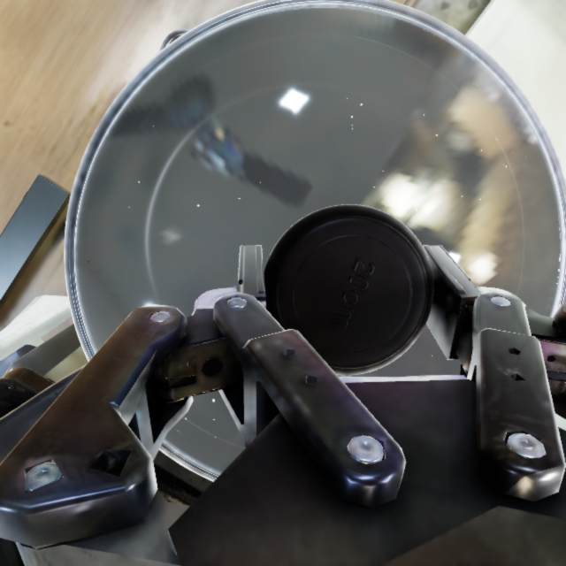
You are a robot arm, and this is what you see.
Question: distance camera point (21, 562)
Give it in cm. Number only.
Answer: 8.2

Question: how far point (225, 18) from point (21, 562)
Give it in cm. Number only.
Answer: 17.6

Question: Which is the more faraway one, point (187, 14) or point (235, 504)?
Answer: point (187, 14)

